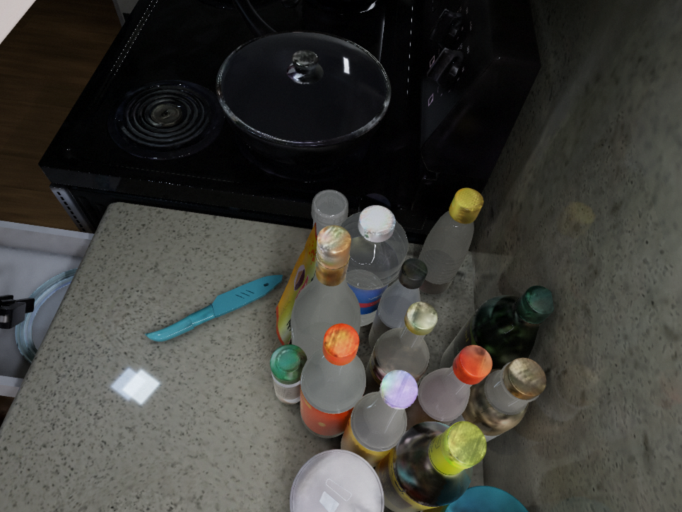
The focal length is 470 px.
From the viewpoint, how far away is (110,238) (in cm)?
71.4

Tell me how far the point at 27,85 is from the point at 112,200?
70.90 inches

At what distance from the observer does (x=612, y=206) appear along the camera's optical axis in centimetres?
36.9

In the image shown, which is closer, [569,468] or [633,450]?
[633,450]

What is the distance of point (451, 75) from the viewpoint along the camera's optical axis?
54.2 cm

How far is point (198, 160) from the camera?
0.745 meters

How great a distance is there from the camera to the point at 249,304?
0.674 m

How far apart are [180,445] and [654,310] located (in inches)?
20.46

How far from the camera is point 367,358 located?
2.112 ft

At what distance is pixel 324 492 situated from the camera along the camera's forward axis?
43.2 cm

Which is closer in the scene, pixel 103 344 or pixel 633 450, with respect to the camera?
pixel 633 450

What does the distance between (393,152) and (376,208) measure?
279mm

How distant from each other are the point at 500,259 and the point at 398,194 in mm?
185

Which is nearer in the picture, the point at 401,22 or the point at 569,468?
the point at 569,468

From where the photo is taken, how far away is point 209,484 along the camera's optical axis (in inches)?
21.65

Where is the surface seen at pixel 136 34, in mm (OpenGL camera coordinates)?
(-389, 421, -893)

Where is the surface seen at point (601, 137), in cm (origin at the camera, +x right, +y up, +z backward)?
(22.5, 10.2, -39.9)
